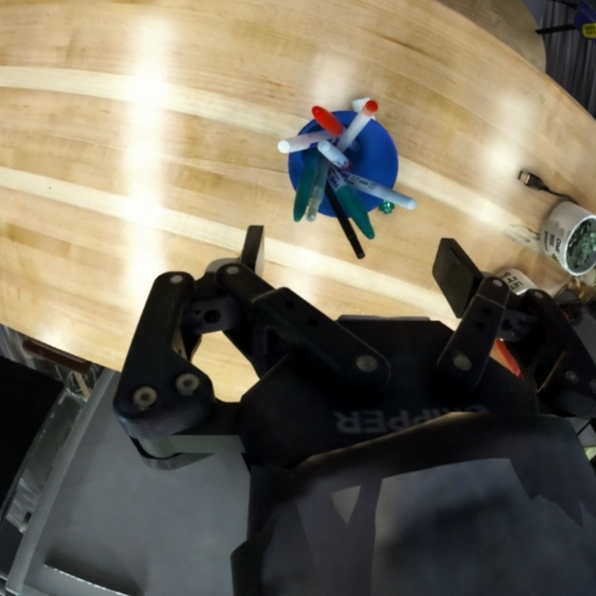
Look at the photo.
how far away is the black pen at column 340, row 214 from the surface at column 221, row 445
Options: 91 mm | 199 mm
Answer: 199 mm
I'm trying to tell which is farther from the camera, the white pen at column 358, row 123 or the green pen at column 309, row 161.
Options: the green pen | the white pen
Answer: the green pen
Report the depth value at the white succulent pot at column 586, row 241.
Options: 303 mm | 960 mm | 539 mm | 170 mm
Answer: 303 mm
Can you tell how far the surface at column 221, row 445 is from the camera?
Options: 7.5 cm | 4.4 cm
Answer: 7.5 cm
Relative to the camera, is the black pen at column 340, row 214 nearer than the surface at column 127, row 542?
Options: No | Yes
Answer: Yes
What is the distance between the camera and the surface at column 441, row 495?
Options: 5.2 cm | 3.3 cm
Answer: 3.3 cm
